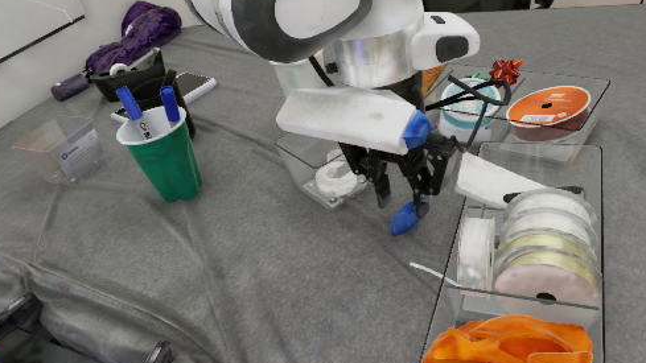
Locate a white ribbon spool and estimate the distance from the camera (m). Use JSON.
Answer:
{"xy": [563, 222], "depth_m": 0.446}

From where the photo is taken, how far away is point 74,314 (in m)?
0.564

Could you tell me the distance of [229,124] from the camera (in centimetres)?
90.7

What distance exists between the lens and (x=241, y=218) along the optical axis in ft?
2.240

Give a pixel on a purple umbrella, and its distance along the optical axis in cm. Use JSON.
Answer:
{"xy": [136, 25], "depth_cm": 129.9}

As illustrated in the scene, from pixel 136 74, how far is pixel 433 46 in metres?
0.830

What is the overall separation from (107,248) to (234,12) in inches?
17.82

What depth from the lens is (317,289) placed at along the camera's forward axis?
1.804ft

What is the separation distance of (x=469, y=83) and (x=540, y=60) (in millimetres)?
226

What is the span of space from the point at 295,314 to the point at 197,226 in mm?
227

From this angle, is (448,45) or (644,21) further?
(644,21)

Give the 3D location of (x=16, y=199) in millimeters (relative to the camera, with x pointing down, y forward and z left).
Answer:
(31, 852, 519)

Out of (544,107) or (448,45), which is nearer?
(448,45)

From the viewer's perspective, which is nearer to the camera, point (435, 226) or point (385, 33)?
point (385, 33)

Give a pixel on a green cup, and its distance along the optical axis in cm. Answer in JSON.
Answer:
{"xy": [172, 148], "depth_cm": 68.2}

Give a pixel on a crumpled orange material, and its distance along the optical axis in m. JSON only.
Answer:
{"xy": [521, 350], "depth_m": 0.421}

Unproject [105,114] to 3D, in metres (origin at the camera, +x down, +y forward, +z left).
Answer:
(-0.141, 1.063, 0.457)

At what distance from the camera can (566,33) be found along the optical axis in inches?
35.84

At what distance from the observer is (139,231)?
0.708 metres

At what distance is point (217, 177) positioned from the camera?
0.777 metres

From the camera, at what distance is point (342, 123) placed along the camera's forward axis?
43.0 cm

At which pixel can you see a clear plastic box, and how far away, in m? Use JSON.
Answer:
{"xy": [68, 151], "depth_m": 0.821}
